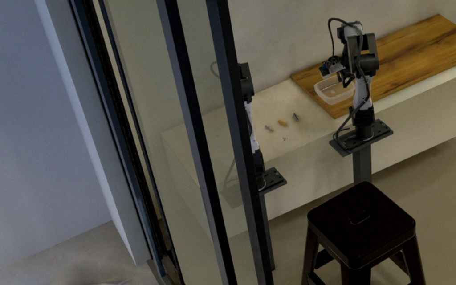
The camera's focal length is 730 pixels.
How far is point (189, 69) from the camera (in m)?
1.24
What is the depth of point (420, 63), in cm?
300.8
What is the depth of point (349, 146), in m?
2.67
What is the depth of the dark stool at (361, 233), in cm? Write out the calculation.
Actual size ≈ 36.6 cm
Edges: (306, 233), (415, 233)
Size in pixels = 415 - 306 = 109 px
Depth = focal length · actual size / size in pixels = 730 · 36.6 / 109 = 245.1 cm
